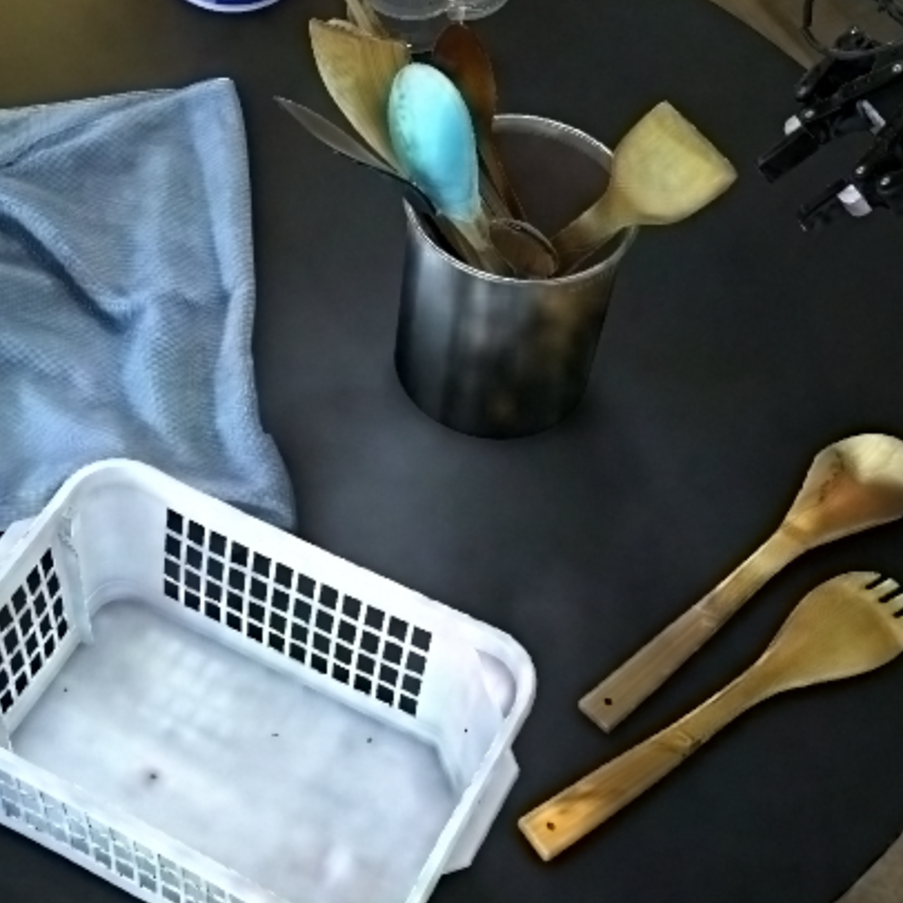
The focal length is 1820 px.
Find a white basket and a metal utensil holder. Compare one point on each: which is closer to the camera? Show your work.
White basket: pixel (130, 779), depth ~ 100.8 cm
Metal utensil holder: pixel (503, 390), depth ~ 113.9 cm
Comparison: 100.8 < 113.9
Closer to the camera: white basket
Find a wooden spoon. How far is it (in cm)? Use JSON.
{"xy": [879, 479], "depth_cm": 117.4}
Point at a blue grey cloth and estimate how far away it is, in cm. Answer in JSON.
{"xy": [61, 299], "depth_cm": 122.7}
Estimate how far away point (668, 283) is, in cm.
128.1
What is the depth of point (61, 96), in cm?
136.8
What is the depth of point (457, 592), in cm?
110.2
